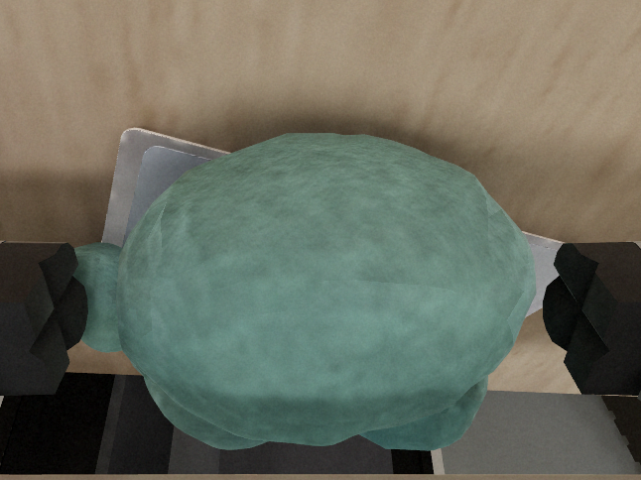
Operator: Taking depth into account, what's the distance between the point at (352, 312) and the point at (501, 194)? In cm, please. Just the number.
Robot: 6
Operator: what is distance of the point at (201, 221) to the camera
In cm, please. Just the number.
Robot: 7
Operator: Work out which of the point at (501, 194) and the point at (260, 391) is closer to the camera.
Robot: point at (260, 391)
